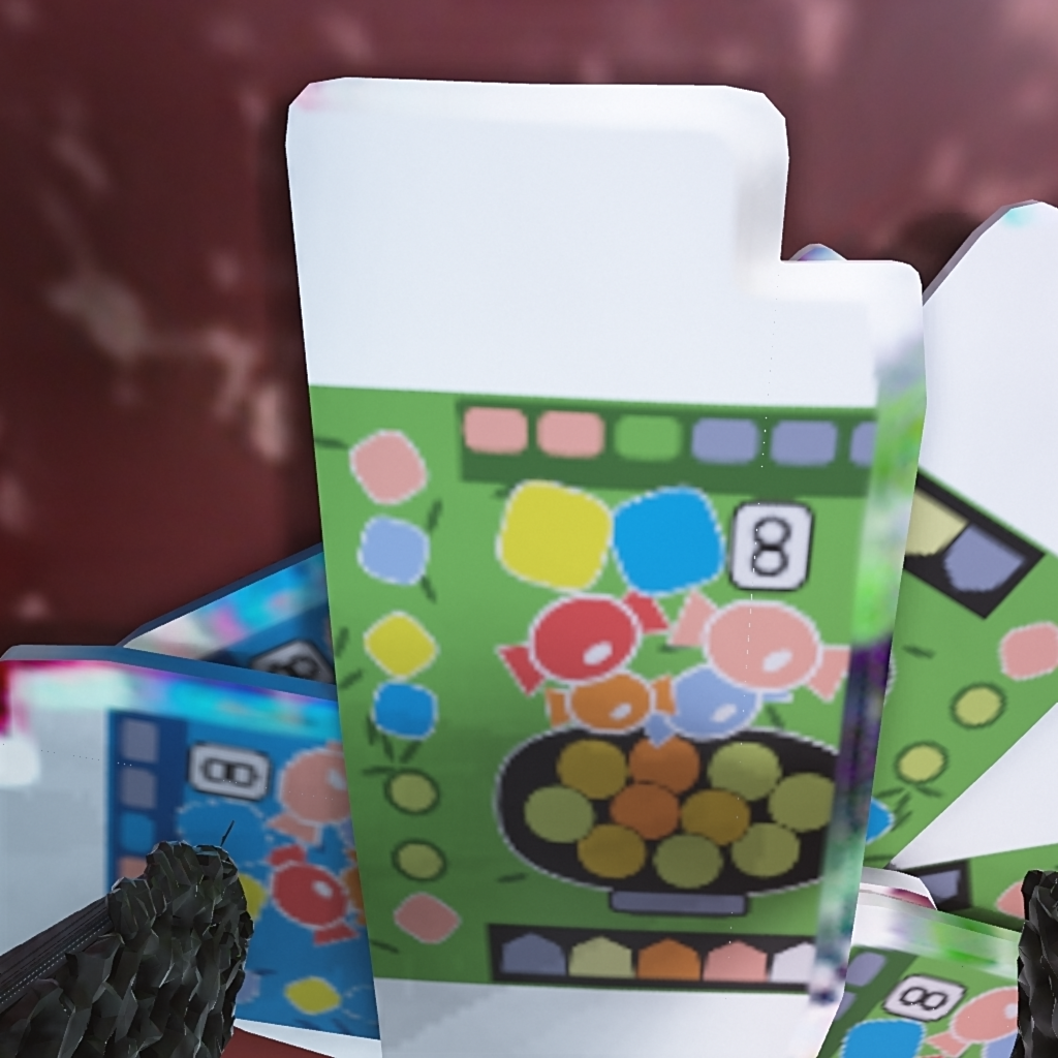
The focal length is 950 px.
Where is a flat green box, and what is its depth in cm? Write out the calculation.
Position in the image: (645, 673)
Edge pixels: (325, 567), (902, 567)
Span in pixels = 902 - 325 = 577 px
Physical span ≈ 6.1 cm
Distance = focal length × physical span / span in pixels = 950 × 6.1 / 577 = 10.0 cm
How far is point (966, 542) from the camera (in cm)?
10.3
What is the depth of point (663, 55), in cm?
8.9
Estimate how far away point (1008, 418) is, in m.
0.096
